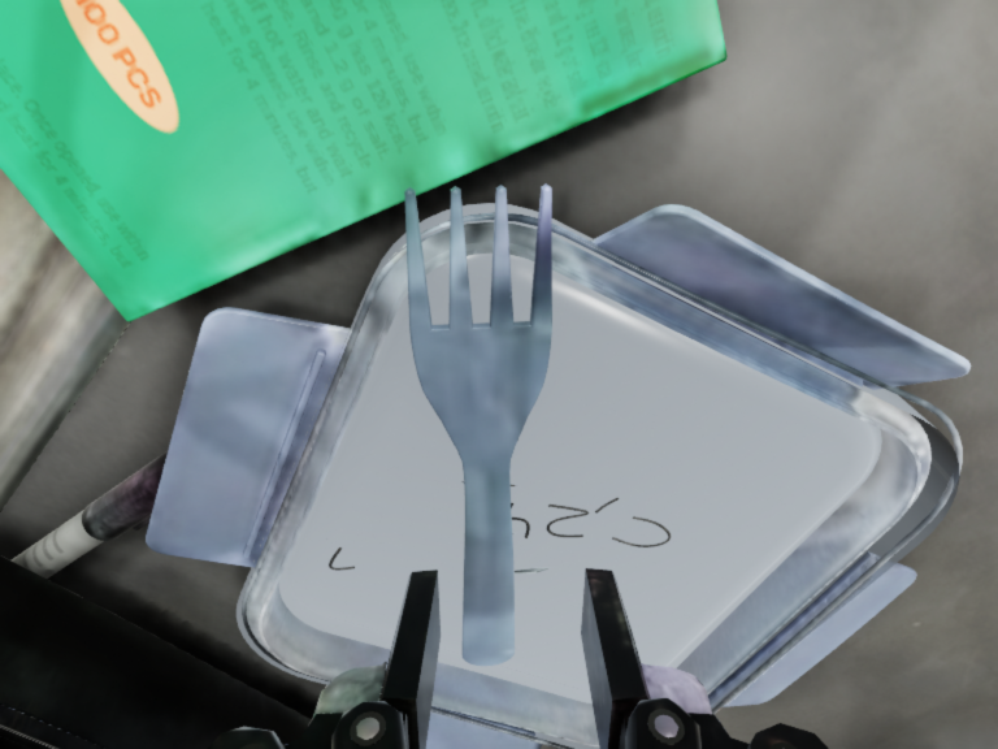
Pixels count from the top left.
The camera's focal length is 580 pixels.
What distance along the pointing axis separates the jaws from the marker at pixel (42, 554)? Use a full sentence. The remaining forward travel before the fingers are even with the marker at pixel (42, 554) is 0.024 m.
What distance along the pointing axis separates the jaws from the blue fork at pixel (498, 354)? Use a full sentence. The remaining forward travel before the fingers are even with the blue fork at pixel (498, 354) is 0.006 m.
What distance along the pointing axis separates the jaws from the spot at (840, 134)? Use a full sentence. The remaining forward travel before the fingers are even with the spot at (840, 134) is 0.020 m.
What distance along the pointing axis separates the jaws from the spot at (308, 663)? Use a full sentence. The remaining forward travel before the fingers are even with the spot at (308, 663) is 0.027 m.
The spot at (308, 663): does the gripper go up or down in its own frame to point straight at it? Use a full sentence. In the gripper's frame, pointing straight at the spot at (308, 663) requires the gripper to move down.
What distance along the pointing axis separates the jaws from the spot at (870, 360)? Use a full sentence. The remaining forward travel before the fingers are even with the spot at (870, 360) is 0.006 m.
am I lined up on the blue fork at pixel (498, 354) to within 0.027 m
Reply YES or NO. NO.
